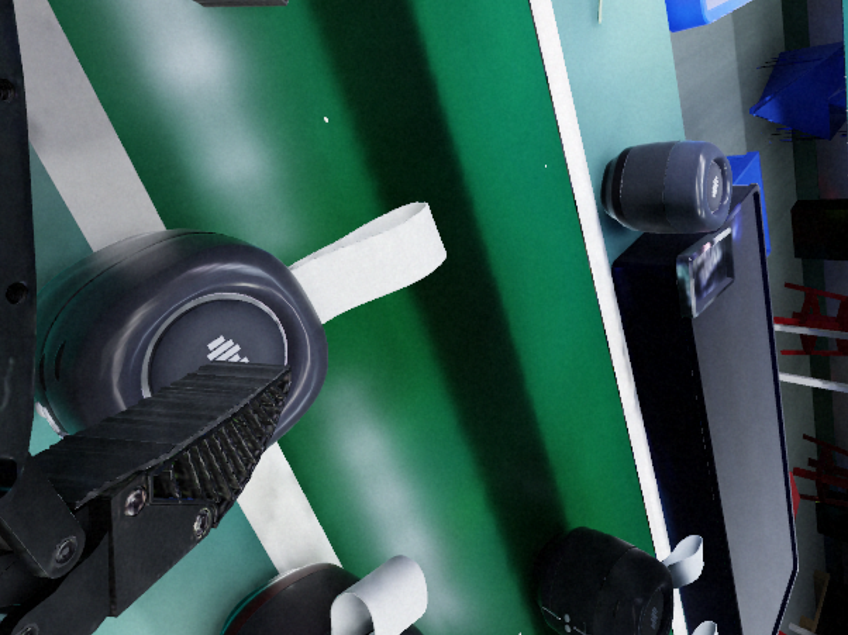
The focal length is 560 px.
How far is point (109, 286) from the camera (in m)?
0.239
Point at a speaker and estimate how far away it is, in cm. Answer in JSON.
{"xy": [682, 172], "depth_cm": 65.8}
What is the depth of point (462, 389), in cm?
57.4
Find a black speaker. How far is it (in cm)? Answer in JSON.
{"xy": [574, 568], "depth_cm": 63.4}
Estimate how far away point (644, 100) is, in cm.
82.7
